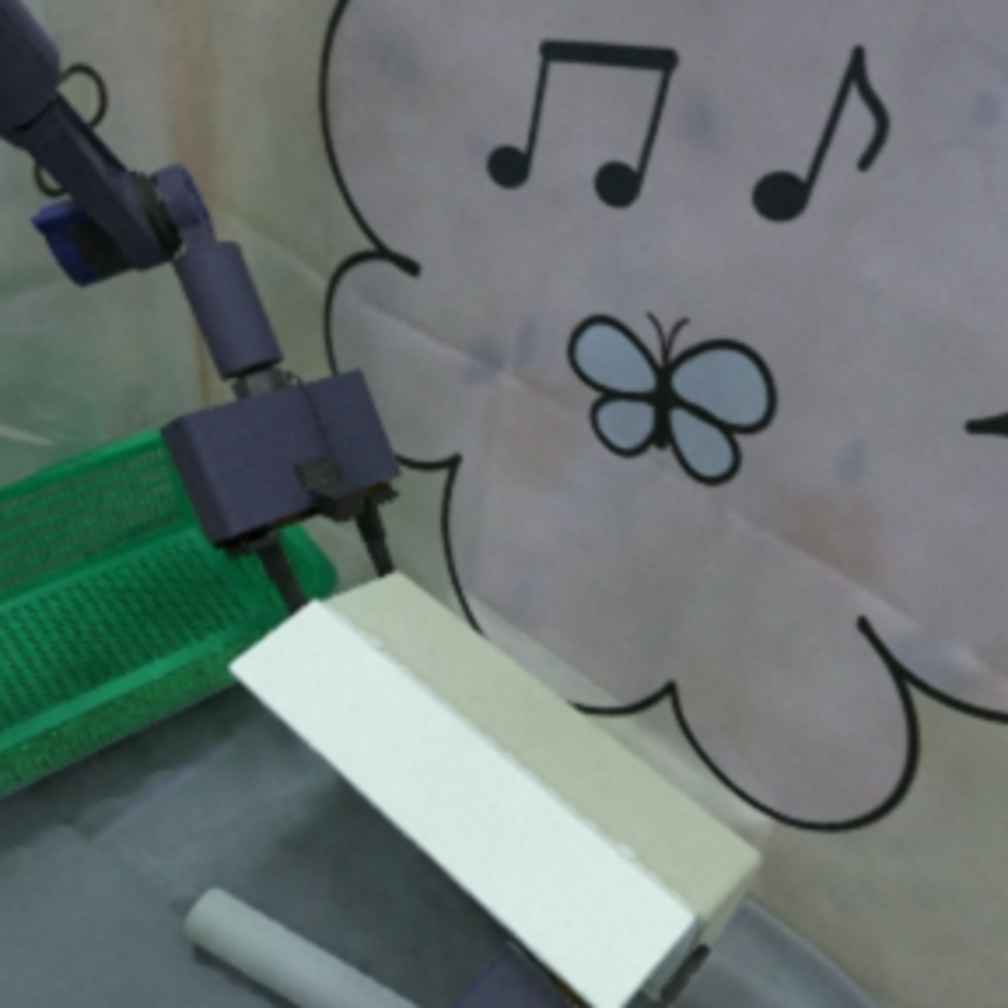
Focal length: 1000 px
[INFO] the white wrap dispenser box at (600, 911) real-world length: 0.338 m
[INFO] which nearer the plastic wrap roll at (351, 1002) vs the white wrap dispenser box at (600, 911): The white wrap dispenser box
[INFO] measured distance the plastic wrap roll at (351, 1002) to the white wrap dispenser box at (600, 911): 0.232 m
